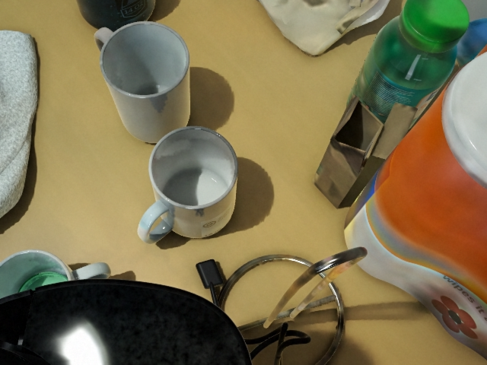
Operator: Am I right that the white mug located at <187, 174> is wider than 0.04 m? Return a boolean.
Robot: True
Operator: Please report the distance between the lens and the white mug located at <187, 174>. Report lengths in meters.
Robot: 0.633
